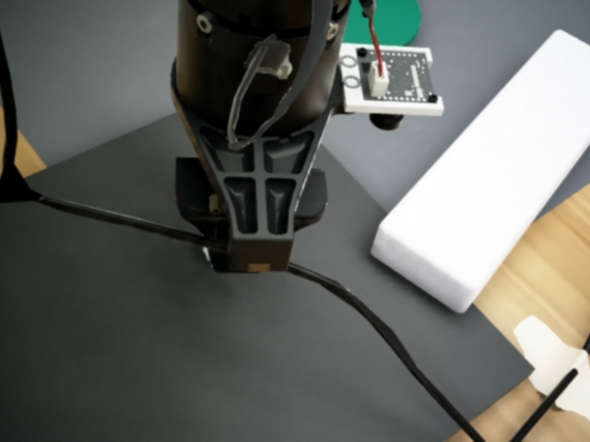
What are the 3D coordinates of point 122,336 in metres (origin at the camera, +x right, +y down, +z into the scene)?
(-0.076, 0.051, 0.366)

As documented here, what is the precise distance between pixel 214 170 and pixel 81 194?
0.153m

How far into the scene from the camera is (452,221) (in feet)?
1.300

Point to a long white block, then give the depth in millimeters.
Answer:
(530,148), 432 millimeters

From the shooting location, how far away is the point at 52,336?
362 millimetres

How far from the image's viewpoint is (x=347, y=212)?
0.422m

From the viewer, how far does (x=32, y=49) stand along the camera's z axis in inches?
18.63

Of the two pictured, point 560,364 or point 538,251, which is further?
point 538,251

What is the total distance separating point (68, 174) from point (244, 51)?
187 millimetres

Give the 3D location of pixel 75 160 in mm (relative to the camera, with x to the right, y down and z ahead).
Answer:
(-111, -30, 421)

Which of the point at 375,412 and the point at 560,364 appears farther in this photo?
the point at 560,364

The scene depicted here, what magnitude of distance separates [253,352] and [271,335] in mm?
12

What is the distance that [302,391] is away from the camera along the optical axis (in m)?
0.361

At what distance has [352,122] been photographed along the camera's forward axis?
1.540 feet

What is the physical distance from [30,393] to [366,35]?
11.26 inches

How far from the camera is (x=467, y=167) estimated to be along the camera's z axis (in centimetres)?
41.8

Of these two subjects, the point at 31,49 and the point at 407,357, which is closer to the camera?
the point at 407,357

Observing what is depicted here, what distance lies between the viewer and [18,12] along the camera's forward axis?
49.0 centimetres
